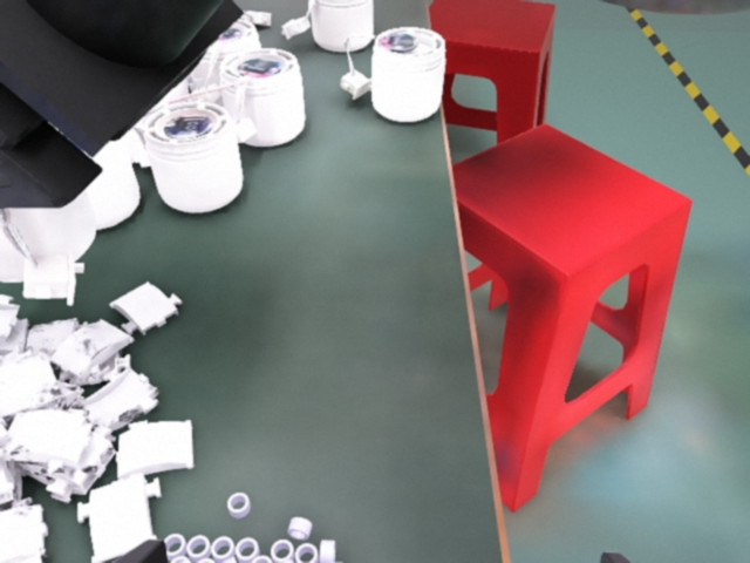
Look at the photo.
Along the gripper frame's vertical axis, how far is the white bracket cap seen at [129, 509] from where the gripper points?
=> 3.3 in down
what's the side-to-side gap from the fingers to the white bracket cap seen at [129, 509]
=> 4.0 in to the left
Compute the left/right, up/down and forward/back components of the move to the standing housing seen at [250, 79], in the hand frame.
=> 4.1 in to the left, 2.6 in up and 13.5 in forward
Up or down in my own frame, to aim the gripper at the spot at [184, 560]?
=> down
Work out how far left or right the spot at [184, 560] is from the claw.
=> 3.0 in to the left
